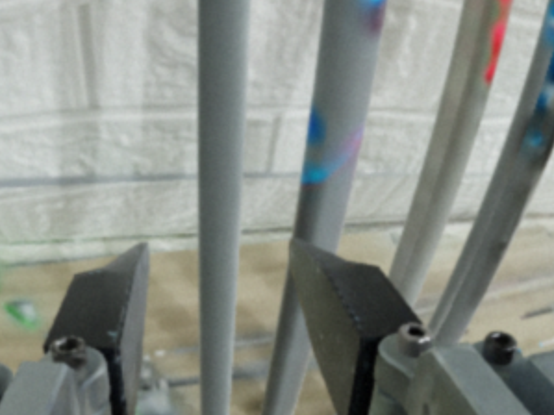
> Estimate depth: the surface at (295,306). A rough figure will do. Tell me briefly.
Roughly 24 centimeters from the viewpoint.
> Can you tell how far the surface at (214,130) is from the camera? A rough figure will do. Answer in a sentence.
The depth is 17 centimeters.
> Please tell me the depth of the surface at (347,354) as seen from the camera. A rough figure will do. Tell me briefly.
Roughly 8 centimeters.
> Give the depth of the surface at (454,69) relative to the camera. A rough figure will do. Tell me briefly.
About 19 centimeters from the camera.
